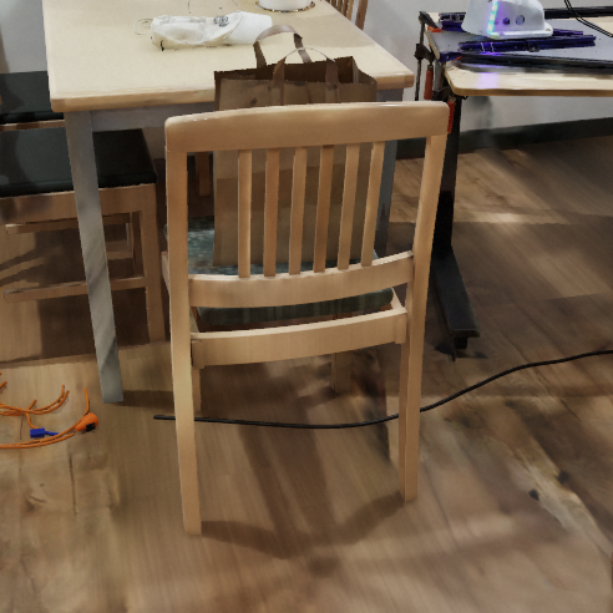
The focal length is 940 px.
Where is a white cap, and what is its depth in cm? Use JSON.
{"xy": [213, 31], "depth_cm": 217.1}
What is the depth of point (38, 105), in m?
2.679
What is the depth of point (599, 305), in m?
2.672
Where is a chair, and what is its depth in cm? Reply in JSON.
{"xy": [238, 128], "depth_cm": 145.2}
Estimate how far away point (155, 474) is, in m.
2.009
